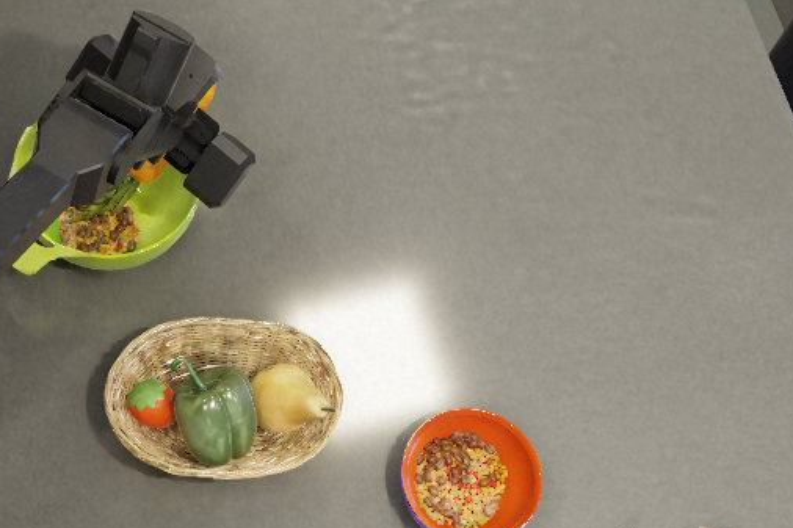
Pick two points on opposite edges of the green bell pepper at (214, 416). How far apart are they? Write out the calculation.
Real size ≈ 9.6 cm
Edge pixels: (213, 368), (217, 466)
Apparent size = √((217 − 213)² + (466 − 368)²) = 98 px
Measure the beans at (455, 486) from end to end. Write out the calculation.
Real size ≈ 9.8 cm
Edge pixels: (442, 524), (476, 432)
Apparent size = √((476 − 442)² + (524 − 432)²) = 98 px
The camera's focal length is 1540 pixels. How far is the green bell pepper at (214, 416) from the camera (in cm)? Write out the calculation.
Distance from the camera = focal length × real size / apparent size = 1540 × 9.6 / 98 = 150.9 cm
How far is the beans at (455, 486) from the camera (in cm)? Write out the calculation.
Distance from the camera = focal length × real size / apparent size = 1540 × 9.8 / 98 = 154.0 cm
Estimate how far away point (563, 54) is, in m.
1.690
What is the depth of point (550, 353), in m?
1.566
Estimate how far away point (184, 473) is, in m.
1.432
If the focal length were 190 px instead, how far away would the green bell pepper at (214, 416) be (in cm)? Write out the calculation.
Distance from the camera = focal length × real size / apparent size = 190 × 9.6 / 98 = 18.6 cm
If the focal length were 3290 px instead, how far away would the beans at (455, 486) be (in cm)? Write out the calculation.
Distance from the camera = focal length × real size / apparent size = 3290 × 9.8 / 98 = 329.0 cm
